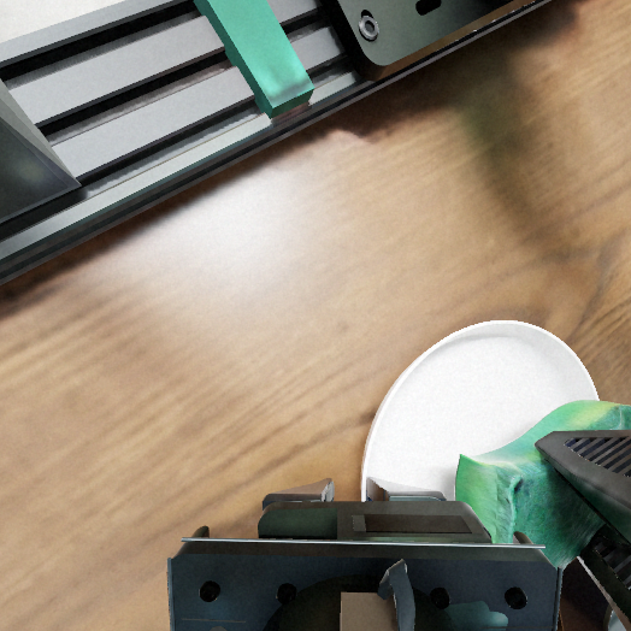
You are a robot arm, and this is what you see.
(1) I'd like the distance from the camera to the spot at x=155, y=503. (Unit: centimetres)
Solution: The depth is 15.5 centimetres.
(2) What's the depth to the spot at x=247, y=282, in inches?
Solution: Its depth is about 7.0 inches.
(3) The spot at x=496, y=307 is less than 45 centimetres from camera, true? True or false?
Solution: true
